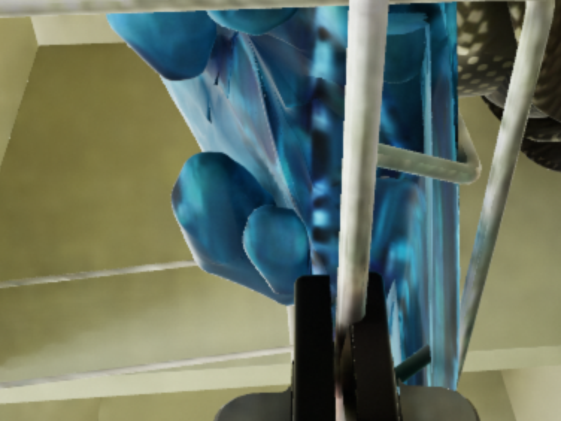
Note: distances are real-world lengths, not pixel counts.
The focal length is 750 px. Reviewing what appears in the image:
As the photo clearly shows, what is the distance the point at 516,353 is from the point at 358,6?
1.064ft

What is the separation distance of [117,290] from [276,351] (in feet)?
0.387

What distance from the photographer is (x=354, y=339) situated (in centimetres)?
12.5

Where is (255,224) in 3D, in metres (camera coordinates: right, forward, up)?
(-0.006, 0.180, -0.003)

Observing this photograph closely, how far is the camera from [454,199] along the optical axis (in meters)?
0.138

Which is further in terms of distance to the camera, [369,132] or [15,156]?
[15,156]

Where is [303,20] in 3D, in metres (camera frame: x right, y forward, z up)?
(0.005, 0.145, 0.037)

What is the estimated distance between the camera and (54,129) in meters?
0.510

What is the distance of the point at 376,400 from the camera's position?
0.373 feet

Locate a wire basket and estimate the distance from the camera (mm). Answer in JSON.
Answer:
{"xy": [366, 91], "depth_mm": 99}

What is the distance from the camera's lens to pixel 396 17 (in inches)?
5.00

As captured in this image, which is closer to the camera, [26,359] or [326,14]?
[326,14]

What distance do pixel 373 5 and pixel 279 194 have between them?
0.342 feet

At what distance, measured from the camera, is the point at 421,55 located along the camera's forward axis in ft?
0.427

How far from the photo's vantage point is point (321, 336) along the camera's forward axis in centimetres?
12.6

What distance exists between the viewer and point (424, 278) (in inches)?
6.53

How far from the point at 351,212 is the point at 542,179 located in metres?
0.388

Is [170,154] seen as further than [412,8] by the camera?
Yes
